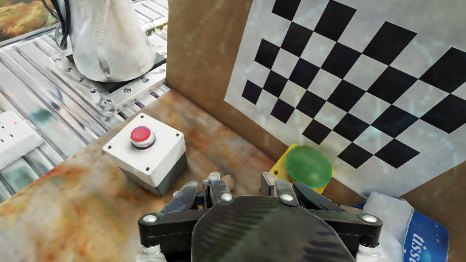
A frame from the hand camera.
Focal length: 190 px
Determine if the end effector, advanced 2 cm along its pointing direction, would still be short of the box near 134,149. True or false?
true
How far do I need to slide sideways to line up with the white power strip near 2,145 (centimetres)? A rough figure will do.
left by 35
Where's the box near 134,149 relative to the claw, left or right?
left
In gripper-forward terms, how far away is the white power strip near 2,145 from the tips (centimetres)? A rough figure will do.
9
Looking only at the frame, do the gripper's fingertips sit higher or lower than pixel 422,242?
higher
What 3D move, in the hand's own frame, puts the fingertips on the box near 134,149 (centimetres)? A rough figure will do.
left by 13, up by 2, forward by 5
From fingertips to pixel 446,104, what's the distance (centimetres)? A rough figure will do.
21
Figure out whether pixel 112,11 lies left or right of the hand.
left
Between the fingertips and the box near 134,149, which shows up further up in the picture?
the box near 134,149
